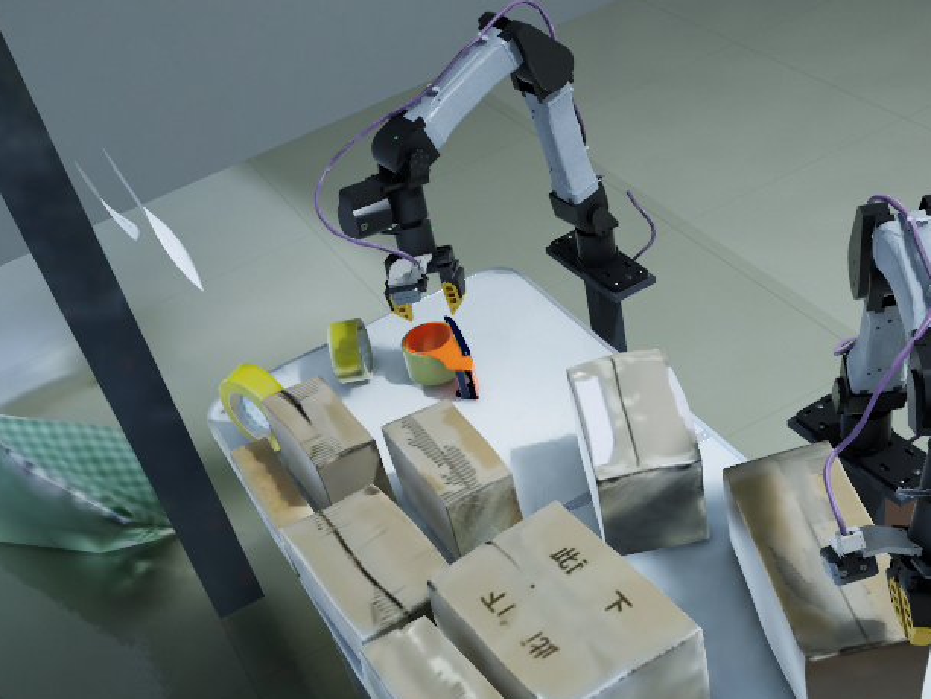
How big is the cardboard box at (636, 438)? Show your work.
Actual span ≈ 26.6 cm
Edges: (615, 353), (664, 548)
Span in the image = √((664 − 615)² + (548 − 353)²) = 201 px
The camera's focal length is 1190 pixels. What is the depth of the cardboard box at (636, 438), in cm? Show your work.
Distance = focal length × actual span / span in the image = 1190 × 26.6 / 201 = 157.5 cm
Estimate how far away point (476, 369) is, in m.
1.870
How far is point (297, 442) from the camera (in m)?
1.620
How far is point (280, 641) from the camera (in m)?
2.548
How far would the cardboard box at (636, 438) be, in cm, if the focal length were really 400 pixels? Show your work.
Distance = focal length × actual span / span in the image = 400 × 26.6 / 201 = 52.9 cm
